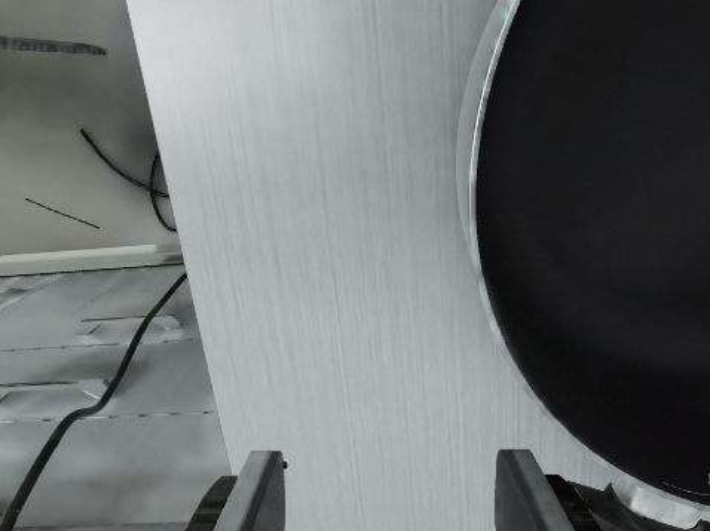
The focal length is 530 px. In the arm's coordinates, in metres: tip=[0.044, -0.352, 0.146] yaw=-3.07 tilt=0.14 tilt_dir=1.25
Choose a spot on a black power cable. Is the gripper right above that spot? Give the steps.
Black power cable: pixel (34, 470)
Where the gripper would land: (401, 263)
Offset right in the image: about -0.277 m
Offset up in the image: about -0.187 m
Image right, in the arm's axes = (cos(yaw), sin(yaw)) = (cos(-3.07), sin(-3.07)) = (-0.997, -0.072)
Image up, in the arm's axes = (-sin(yaw), cos(yaw)) = (0.072, -0.997)
Move = offset right * image right + offset up * image up = -0.277 * (-0.997, -0.072) + (-0.187) * (0.072, -0.997) = (0.263, 0.206) m
New position = tip + move = (0.044, -0.352) + (0.263, 0.206) = (0.307, -0.146) m
Distance to move = sqrt(0.263^2 + 0.206^2) = 0.334 m
Lined up (within 0.02 m)? 0.334 >= 0.02, so no
